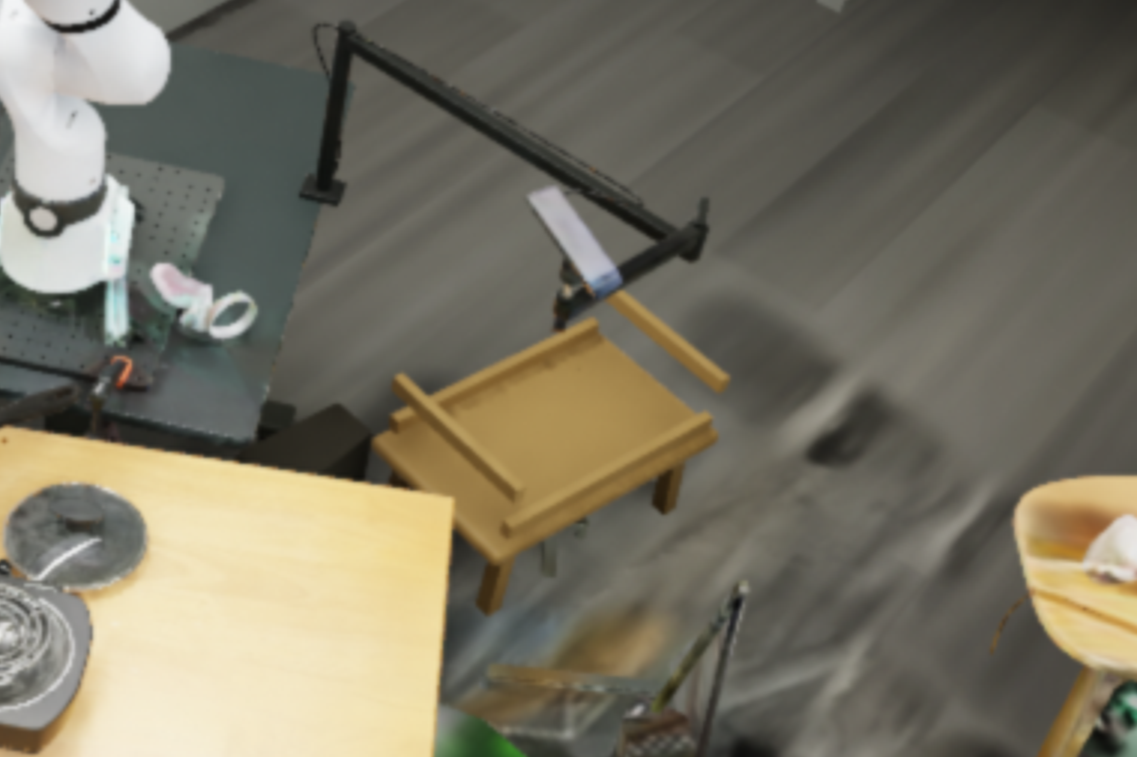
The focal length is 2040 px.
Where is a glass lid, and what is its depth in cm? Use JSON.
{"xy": [85, 534], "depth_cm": 238.4}
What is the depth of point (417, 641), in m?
2.368
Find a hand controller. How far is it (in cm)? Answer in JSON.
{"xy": [198, 297], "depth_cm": 269.3}
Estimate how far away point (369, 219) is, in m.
4.129
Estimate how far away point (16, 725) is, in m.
2.131
